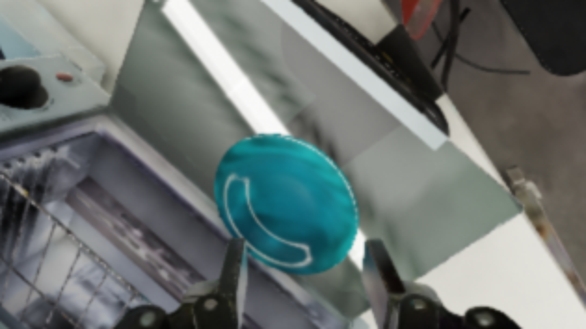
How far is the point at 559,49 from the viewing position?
0.204 meters

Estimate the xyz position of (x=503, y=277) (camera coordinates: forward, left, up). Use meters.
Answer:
(0.257, -0.147, -0.083)

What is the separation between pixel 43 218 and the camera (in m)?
0.293

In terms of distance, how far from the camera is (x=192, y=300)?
4.66 inches

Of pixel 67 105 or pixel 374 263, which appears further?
pixel 67 105

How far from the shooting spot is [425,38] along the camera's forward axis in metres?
0.921

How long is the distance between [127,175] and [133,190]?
0.044 feet

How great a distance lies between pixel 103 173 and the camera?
30.0 cm

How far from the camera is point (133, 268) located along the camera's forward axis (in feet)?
1.086

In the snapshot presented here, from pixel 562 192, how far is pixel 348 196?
0.955m

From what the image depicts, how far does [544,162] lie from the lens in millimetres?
922

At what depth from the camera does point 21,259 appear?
30.1 centimetres

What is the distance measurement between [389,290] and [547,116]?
0.957 metres

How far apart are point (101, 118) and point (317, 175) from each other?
0.172 metres

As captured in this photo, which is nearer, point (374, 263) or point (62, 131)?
point (374, 263)

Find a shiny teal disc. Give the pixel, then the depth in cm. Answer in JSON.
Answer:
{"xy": [261, 171], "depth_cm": 23.6}

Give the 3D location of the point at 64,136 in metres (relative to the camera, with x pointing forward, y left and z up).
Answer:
(0.243, 0.159, 0.017)
